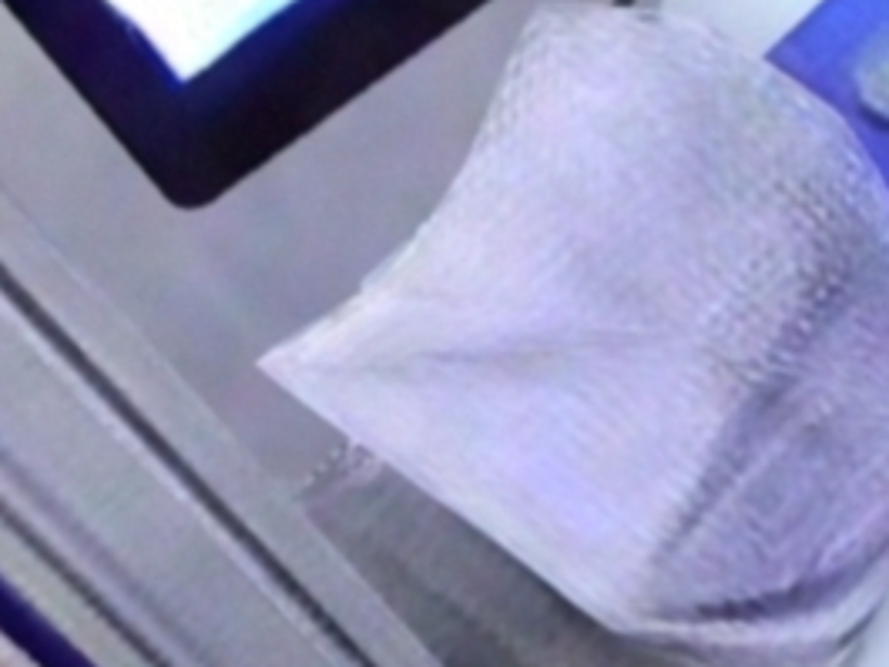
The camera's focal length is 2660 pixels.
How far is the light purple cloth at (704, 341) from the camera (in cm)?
60.5
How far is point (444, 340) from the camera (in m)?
0.67
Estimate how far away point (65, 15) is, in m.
0.50
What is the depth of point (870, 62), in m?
0.68
